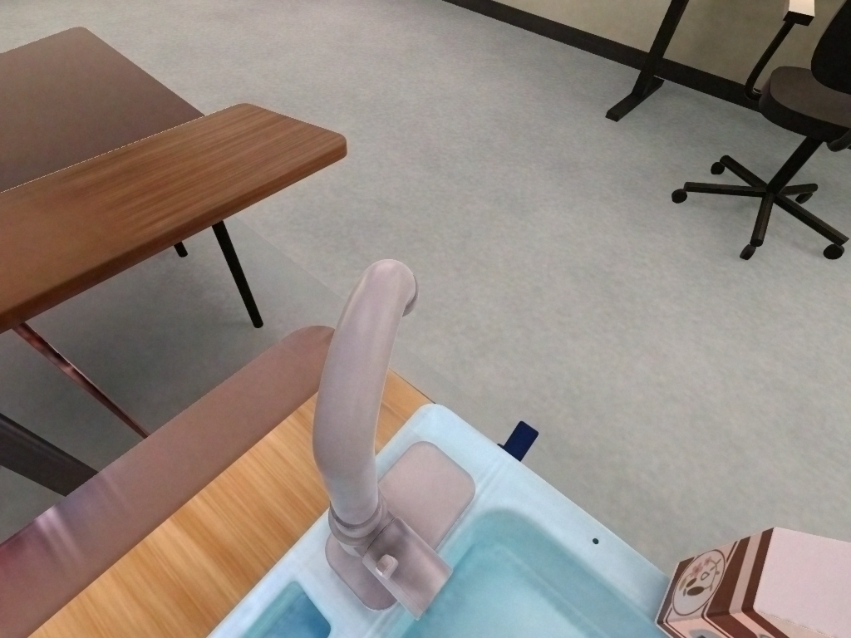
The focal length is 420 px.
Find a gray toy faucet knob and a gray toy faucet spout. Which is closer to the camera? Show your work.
Gray toy faucet knob: pixel (405, 573), depth ≈ 18.0 cm
Gray toy faucet spout: pixel (386, 299), depth ≈ 13.2 cm
Comparison: 13.2 < 18.0
Closer to the camera: gray toy faucet spout
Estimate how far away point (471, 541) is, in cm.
27.3
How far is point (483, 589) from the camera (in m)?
0.271
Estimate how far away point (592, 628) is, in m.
0.260
